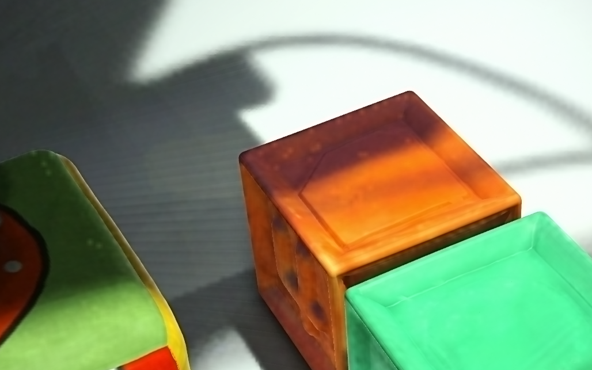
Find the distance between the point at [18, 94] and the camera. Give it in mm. 463
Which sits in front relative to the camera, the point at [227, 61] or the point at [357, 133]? point at [357, 133]
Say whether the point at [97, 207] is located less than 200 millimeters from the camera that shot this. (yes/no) no
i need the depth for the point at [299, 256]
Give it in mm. 329
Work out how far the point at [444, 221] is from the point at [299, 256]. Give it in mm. 39
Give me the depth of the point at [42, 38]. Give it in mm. 489
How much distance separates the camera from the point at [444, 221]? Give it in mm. 314
